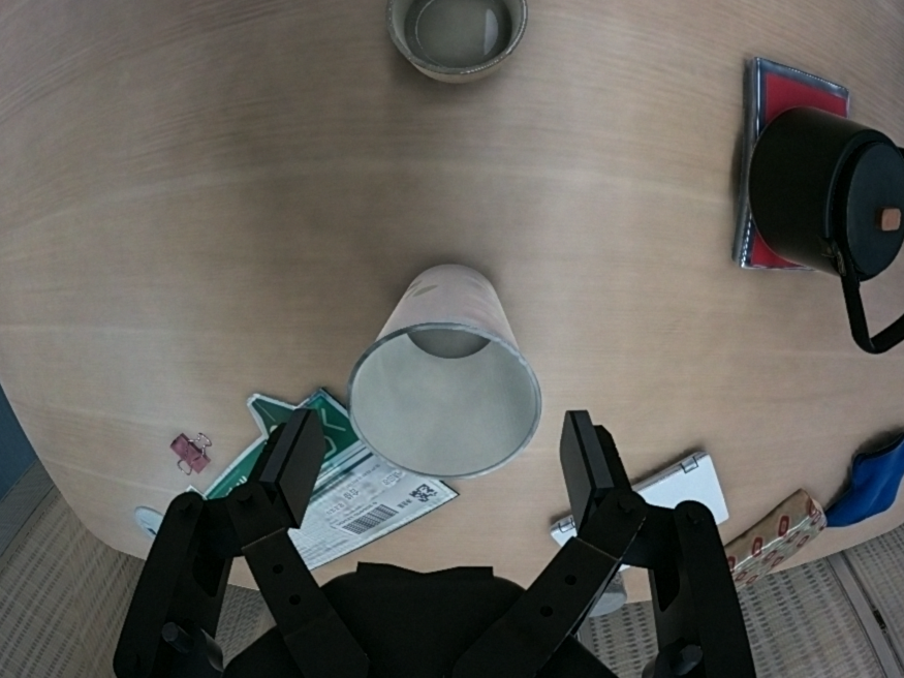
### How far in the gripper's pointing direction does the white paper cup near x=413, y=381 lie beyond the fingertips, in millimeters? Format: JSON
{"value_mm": 62}

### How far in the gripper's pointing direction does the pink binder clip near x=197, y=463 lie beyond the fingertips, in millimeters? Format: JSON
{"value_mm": 90}

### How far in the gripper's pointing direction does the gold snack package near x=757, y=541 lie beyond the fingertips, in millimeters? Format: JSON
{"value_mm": 79}

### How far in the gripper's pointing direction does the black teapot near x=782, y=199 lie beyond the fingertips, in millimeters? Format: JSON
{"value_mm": 57}

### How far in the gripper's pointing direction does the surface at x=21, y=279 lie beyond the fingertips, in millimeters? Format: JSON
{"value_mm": 99}

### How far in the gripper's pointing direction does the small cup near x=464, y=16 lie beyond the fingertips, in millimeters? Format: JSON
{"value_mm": 95}

